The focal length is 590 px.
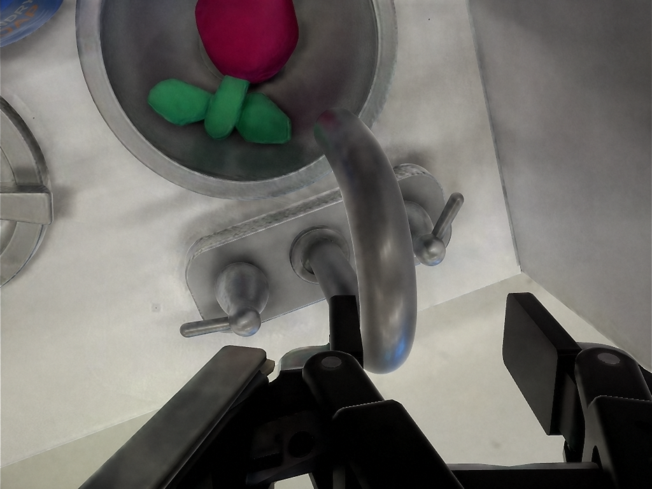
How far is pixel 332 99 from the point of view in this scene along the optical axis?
1.171 feet

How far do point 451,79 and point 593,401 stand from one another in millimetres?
263

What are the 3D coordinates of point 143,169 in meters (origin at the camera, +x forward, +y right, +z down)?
(0.318, -0.099, -0.041)

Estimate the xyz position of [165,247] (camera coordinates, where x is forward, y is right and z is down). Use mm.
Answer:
(336, -92, 2)

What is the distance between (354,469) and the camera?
0.294ft

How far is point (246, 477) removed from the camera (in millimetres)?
115

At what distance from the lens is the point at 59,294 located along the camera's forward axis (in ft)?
1.095

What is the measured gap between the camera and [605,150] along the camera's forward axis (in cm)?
24.6

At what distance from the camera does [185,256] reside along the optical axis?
339mm

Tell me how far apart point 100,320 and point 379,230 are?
22.5 centimetres

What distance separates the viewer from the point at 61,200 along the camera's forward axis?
0.316 m

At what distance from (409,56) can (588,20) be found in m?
0.114

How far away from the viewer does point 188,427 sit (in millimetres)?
94

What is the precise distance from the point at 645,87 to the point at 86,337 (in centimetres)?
31.0

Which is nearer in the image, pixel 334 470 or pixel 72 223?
pixel 334 470

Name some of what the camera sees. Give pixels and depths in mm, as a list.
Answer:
- toy tap spout [382,212]: 183 mm
- toy tap knob [423,240]: 294 mm
- pink radish plushie [246,49]: 318 mm

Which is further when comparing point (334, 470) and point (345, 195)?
point (345, 195)

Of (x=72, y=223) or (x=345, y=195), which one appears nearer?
(x=345, y=195)
